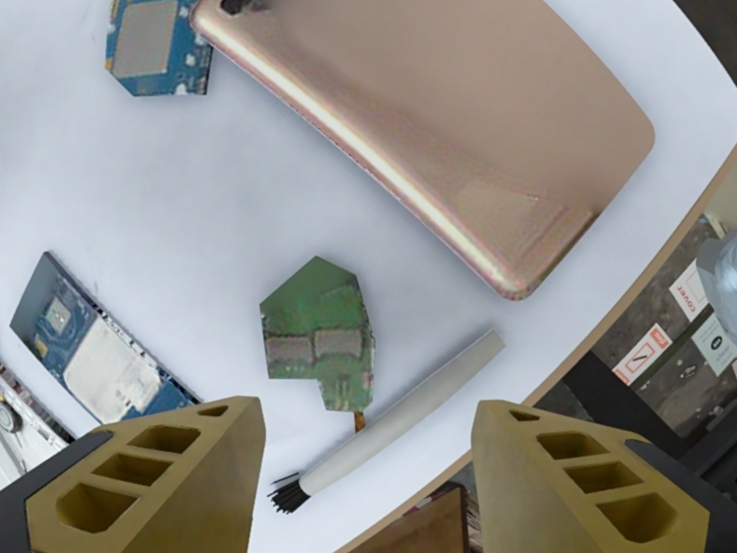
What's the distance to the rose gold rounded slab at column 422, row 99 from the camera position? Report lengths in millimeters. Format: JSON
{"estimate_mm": 122}
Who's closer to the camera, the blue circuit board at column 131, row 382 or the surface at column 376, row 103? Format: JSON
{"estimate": "surface at column 376, row 103"}
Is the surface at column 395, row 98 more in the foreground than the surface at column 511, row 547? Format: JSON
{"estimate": false}
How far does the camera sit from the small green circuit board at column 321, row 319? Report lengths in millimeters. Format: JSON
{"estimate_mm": 141}
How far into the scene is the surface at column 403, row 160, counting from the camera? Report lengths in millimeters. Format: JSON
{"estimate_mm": 126}
